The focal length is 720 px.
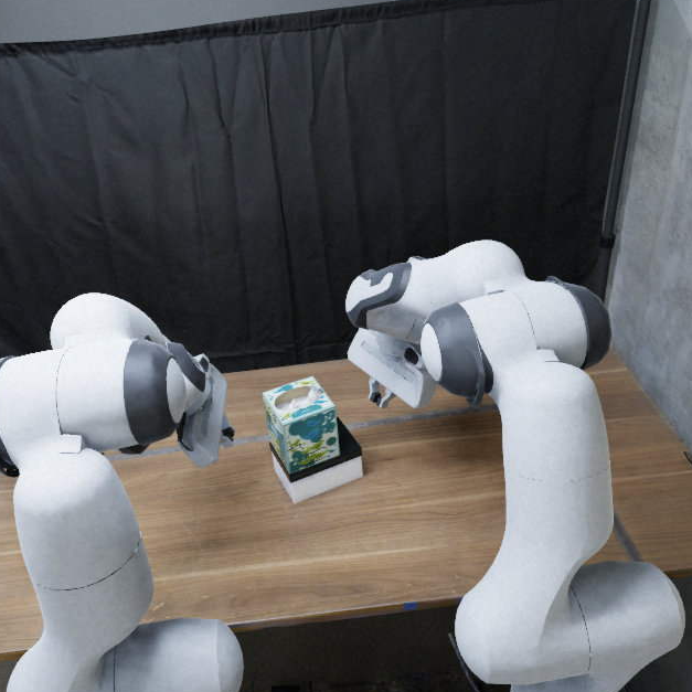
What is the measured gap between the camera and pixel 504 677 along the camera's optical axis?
79.3 centimetres

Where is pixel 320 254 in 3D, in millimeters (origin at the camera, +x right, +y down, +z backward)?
(-60, -217, -1698)

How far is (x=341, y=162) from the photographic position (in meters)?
1.574

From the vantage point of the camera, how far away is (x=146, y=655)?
77.8 cm

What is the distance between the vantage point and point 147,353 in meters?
0.711

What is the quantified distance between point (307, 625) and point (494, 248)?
5.575ft

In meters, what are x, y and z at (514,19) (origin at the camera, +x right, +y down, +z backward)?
(0.343, -0.664, -1.455)

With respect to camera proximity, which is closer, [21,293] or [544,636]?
[544,636]

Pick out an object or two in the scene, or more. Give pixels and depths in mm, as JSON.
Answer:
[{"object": "white box", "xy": [298, 487], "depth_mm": 1458}, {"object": "teal bird tissue box", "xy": [320, 440], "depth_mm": 1422}, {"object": "black lid", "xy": [348, 454], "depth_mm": 1473}]

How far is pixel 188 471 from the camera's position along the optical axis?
157.5 cm

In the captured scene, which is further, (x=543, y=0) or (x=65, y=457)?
(x=543, y=0)

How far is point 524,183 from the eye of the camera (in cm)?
165.4

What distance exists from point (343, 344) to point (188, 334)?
15.52 inches

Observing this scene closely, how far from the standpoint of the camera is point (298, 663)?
2.142 meters

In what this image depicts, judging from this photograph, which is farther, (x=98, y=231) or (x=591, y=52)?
(x=98, y=231)

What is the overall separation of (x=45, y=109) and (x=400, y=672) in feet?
5.697

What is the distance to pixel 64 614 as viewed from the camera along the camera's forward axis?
691mm

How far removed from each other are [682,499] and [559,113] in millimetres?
833
